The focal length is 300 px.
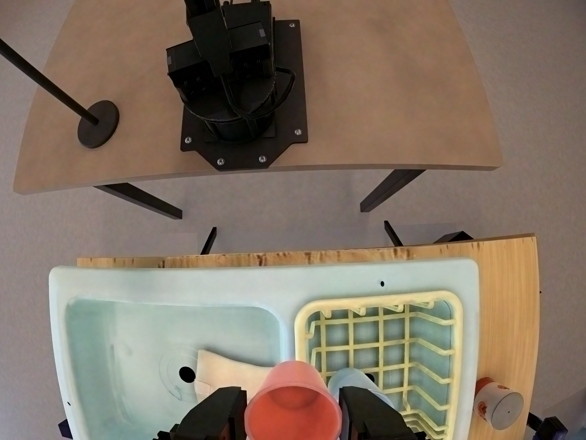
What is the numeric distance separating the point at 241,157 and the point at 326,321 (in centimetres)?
20.6

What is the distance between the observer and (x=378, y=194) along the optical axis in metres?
0.821

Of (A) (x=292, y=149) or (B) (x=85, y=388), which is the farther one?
(A) (x=292, y=149)

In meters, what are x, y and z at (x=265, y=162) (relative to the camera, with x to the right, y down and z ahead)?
(-0.032, -0.067, 0.339)

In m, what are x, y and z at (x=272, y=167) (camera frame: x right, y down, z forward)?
(-0.024, -0.062, 0.346)

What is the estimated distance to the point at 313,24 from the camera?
1.232ft

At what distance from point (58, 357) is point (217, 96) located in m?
0.299

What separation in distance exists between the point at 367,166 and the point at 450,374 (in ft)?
0.814

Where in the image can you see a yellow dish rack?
[434,295]

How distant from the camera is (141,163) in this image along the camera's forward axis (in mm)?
346

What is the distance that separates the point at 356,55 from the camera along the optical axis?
14.41 inches

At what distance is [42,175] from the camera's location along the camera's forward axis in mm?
347

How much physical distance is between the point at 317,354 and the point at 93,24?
0.660m

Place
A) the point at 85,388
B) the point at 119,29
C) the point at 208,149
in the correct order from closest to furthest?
the point at 85,388
the point at 208,149
the point at 119,29

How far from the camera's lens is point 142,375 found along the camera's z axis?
254mm

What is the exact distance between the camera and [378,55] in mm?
366

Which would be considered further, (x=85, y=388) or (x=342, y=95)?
(x=342, y=95)

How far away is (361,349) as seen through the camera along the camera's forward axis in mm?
253
